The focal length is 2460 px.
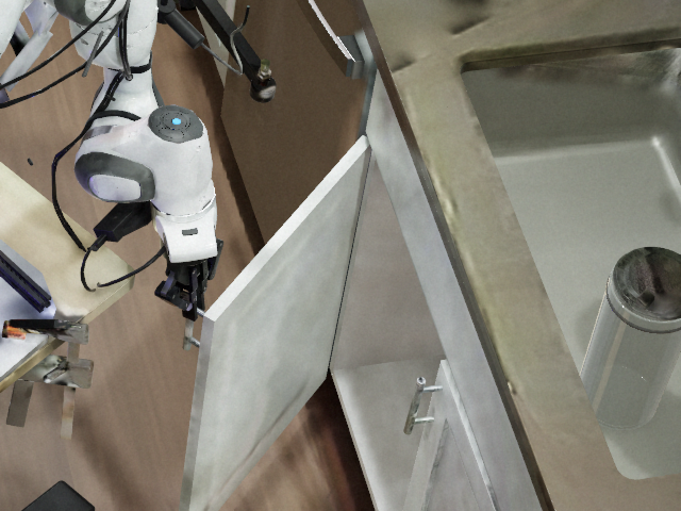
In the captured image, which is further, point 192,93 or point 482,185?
point 192,93

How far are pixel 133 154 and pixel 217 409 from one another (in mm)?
553

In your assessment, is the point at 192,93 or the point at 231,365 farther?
the point at 192,93

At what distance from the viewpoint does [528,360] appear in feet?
10.29

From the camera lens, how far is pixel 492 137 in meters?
3.62

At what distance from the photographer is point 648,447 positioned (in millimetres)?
3349

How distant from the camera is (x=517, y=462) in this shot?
3134mm

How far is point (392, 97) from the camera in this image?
3.44 meters

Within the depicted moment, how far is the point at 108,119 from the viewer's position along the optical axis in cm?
324.4

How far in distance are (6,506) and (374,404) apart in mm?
620

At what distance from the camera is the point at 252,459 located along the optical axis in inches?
154.59

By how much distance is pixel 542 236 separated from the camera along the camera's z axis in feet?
11.70

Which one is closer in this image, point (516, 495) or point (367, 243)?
point (516, 495)

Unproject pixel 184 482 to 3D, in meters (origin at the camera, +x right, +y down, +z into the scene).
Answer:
(-0.235, 0.342, 3.701)

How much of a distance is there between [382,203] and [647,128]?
41.7 centimetres

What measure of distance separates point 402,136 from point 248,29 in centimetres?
80.3

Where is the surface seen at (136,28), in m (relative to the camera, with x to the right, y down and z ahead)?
(-0.252, -0.281, 3.037)

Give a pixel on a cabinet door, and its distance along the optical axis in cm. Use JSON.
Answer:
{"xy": [277, 324], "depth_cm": 366.6}
